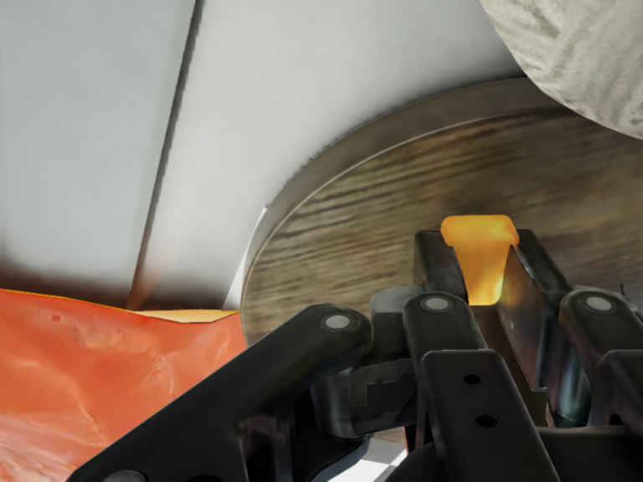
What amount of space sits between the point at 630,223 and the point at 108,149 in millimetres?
139

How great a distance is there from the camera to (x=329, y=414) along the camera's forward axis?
0.119m

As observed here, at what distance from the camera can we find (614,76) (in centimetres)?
9.4

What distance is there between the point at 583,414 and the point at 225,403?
0.221 ft

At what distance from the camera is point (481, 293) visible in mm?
160

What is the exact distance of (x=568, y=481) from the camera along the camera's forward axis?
0.084 meters

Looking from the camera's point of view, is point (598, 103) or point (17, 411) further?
point (17, 411)

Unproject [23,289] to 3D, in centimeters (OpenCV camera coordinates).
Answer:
(-9.6, 1.6, 21.8)

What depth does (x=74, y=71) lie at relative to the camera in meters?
0.158

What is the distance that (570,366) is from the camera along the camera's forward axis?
0.400ft

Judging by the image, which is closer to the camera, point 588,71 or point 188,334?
point 588,71

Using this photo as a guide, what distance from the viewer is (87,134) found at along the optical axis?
0.564 feet

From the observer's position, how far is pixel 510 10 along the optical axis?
96 mm

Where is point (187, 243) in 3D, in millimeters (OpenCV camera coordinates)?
(-42, 1, 211)

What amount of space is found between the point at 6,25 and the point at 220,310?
0.378ft

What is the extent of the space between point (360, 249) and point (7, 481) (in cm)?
17.2

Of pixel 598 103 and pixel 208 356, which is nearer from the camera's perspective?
pixel 598 103
